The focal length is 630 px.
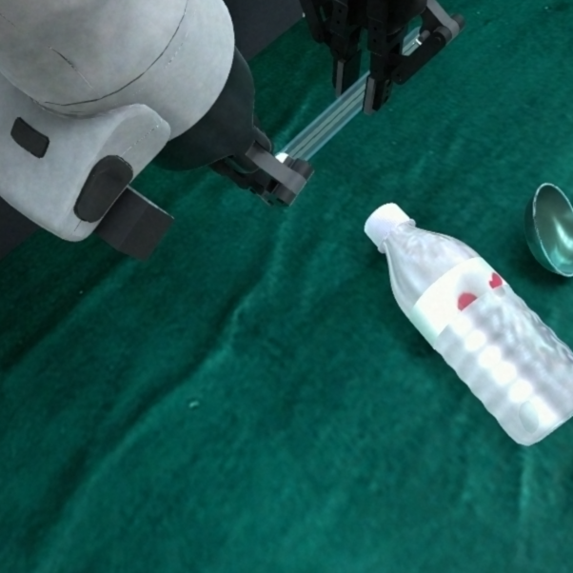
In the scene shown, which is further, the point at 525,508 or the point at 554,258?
the point at 554,258

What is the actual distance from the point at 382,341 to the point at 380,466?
0.094 meters

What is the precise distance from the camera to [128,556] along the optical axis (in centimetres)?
39.4

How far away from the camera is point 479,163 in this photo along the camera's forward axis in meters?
0.563

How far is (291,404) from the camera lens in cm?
44.6

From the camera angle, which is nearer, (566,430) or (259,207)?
(566,430)

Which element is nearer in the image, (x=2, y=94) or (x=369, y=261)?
(x=2, y=94)

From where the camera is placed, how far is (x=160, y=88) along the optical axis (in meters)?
0.242

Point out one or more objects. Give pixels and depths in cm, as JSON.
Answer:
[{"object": "test tube", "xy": [341, 113], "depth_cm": 47.6}, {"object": "ladle", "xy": [552, 239], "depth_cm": 51.5}, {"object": "clear plastic bottle", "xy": [554, 386], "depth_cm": 38.2}]

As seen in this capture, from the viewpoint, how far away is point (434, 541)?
0.399m

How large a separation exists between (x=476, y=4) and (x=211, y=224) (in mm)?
404

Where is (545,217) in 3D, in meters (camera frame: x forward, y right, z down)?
(0.514, 0.213, -0.057)

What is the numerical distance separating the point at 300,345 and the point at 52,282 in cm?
20.3

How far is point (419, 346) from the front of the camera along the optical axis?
46.9cm

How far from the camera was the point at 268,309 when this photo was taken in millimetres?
485

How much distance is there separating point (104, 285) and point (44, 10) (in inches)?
12.81

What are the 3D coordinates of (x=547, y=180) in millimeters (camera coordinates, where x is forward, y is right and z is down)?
(553, 231, -94)

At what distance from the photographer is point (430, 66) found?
631mm
